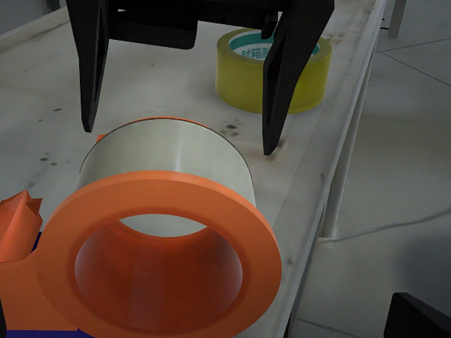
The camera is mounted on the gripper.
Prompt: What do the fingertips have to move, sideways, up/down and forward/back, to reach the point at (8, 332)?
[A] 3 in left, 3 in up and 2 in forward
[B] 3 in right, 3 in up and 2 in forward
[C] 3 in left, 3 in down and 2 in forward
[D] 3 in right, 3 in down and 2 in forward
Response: [C]

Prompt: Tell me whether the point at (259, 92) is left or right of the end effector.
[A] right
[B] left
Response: [A]

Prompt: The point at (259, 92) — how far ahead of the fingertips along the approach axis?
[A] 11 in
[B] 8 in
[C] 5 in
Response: [A]

